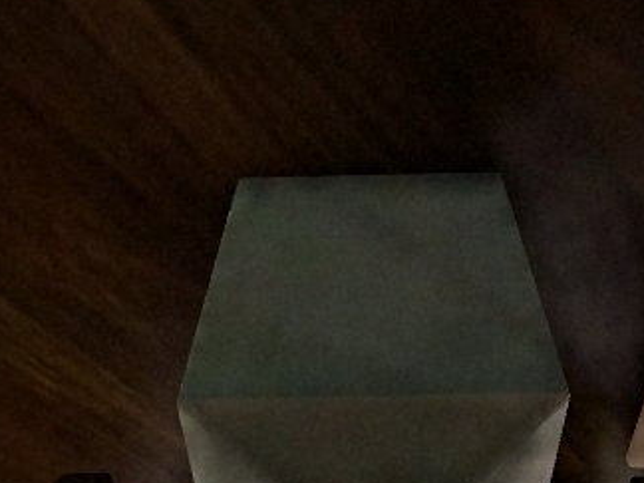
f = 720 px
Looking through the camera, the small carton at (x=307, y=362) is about 9.8 centimeters away.
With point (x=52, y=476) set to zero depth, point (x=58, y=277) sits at -4.3 centimeters.
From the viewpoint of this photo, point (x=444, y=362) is 9.7 centimeters away.
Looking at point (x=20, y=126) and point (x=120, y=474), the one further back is point (x=120, y=474).
